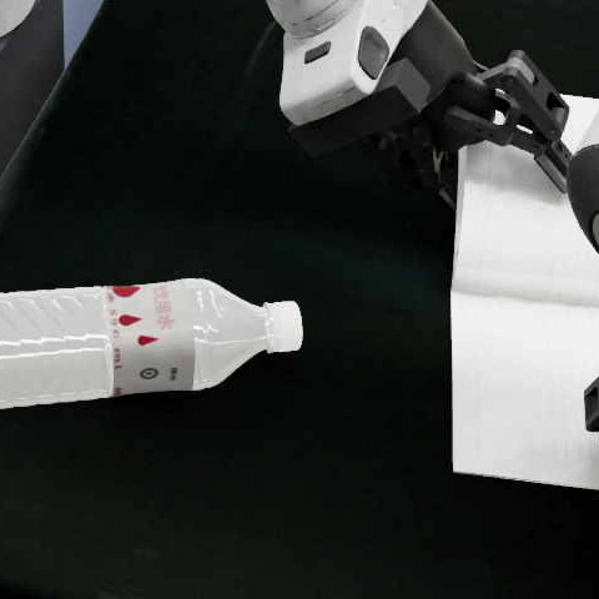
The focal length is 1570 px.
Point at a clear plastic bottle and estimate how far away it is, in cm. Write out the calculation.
Pixel: (220, 335)
Opposite edges: (101, 287), (110, 396)
Size in the image = sqrt((110 - 101)^2 + (396 - 287)^2) = 109 px
Actual size: about 6.7 cm
Depth = focal length * actual size / size in the image = 1570 * 6.7 / 109 = 96.5 cm
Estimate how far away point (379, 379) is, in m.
1.013
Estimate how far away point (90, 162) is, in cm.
111.9
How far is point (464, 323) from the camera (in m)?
1.050
